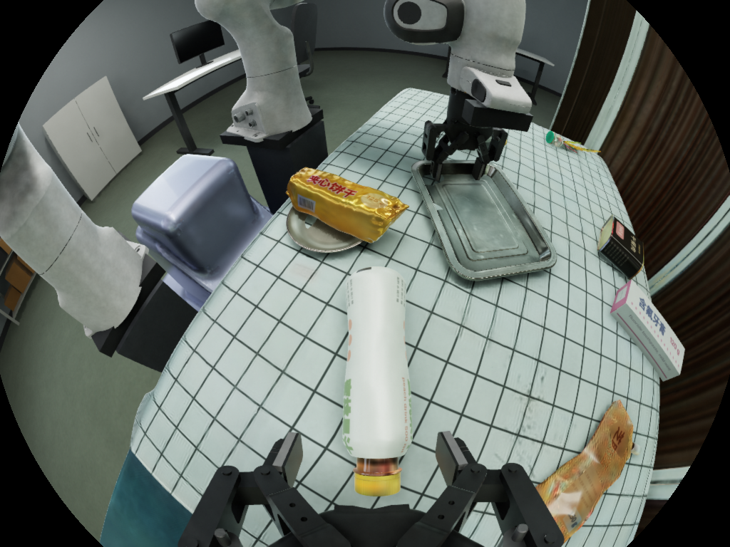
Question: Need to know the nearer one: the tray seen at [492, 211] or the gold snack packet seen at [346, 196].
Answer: gold snack packet

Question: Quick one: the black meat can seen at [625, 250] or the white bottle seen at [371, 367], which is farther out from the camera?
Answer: black meat can

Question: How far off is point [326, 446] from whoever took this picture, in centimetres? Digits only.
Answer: 21.3

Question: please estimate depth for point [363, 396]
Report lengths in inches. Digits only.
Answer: 7.5

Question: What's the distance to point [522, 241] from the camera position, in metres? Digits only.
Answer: 0.340

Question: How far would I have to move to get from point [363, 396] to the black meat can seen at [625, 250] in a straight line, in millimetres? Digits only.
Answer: 467

